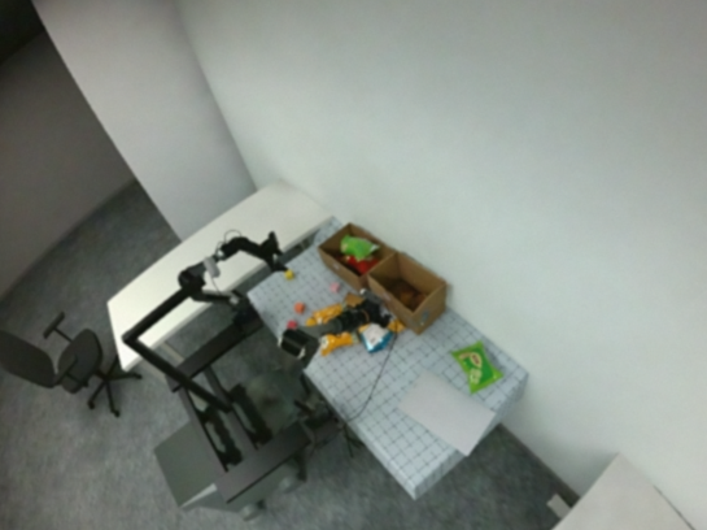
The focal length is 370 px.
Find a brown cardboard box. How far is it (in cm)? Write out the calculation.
Pixel: (401, 272)
Opposite edges: (379, 263), (440, 315)
Size in pixels = sqrt((440 - 379)**2 + (315 - 263)**2) = 80 px
Real size ~ 33.5 cm
Depth = focal length * real size / size in pixels = 370 * 33.5 / 80 = 154.9 cm
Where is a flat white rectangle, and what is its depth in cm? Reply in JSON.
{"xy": [454, 412], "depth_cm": 128.9}
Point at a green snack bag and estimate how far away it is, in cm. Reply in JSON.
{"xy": [483, 369], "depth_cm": 128.5}
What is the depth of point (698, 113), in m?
0.320
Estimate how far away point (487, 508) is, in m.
1.697
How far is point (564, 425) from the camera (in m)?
1.295
